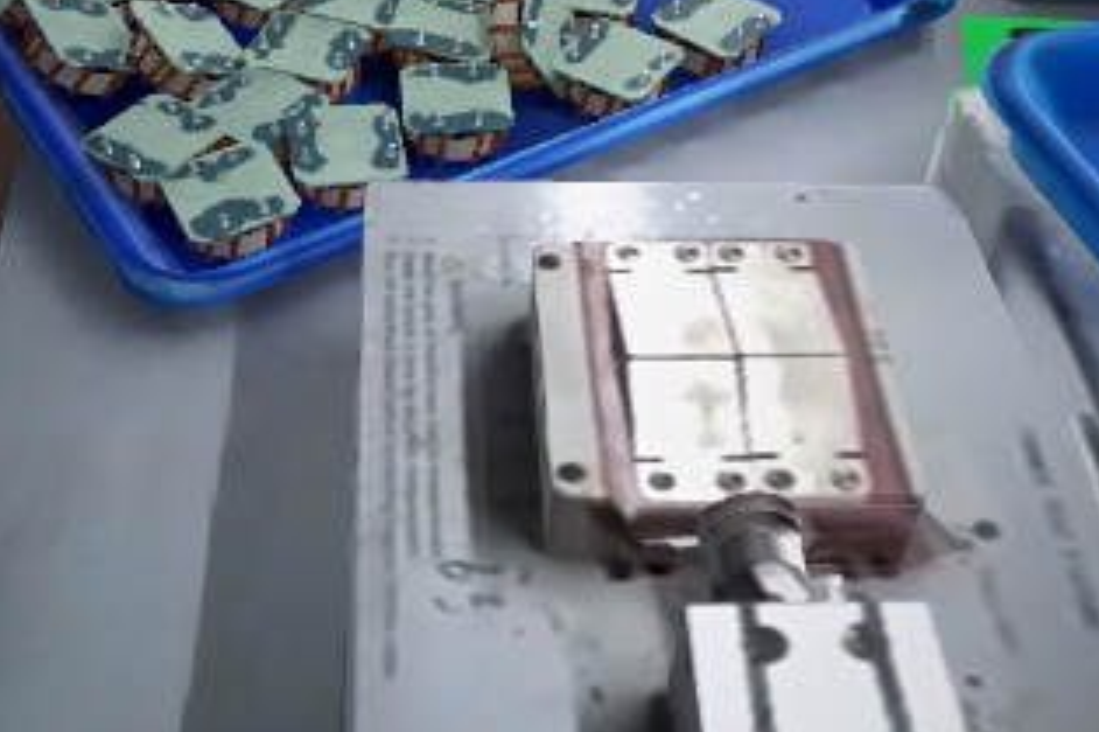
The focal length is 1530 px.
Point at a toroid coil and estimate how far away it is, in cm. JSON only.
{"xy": [180, 138], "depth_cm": 48.8}
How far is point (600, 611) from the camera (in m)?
0.331
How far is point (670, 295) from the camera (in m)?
0.363
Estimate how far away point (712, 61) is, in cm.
53.8
